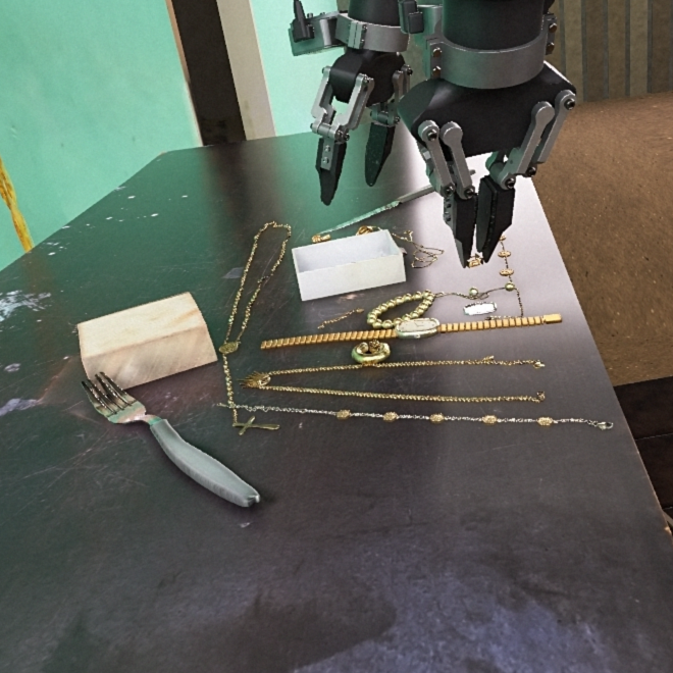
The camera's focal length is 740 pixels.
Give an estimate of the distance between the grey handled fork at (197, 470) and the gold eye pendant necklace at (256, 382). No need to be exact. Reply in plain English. It comes to 10 centimeters.
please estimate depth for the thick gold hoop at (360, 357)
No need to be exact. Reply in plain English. I'd estimate 48 centimeters.
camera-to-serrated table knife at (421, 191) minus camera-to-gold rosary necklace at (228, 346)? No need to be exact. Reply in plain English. It's 25 centimeters deeper.
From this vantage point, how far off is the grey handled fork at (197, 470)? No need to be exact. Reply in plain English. Roughly 39 centimeters from the viewpoint.
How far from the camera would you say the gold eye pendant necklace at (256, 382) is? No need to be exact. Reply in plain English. The depth is 48 centimeters.
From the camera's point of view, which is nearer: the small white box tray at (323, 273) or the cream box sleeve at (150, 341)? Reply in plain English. The cream box sleeve is closest.
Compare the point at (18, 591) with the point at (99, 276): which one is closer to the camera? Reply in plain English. The point at (18, 591).
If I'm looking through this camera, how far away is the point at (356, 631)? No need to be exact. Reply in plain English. Its depth is about 29 centimeters.
